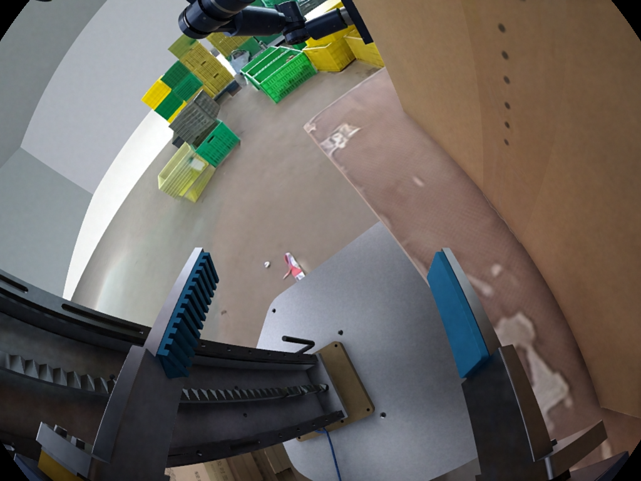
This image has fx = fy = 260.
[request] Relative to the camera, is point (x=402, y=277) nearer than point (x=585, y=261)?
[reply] No
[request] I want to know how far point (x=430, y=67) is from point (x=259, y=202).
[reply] Taking depth into account, point (x=430, y=67) and point (x=259, y=202) are 148.4 cm apart.
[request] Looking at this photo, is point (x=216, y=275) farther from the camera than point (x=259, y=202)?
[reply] No
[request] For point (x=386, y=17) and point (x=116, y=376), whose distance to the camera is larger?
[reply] Seen from the camera, of point (x=386, y=17) and point (x=116, y=376) the further one is point (x=116, y=376).
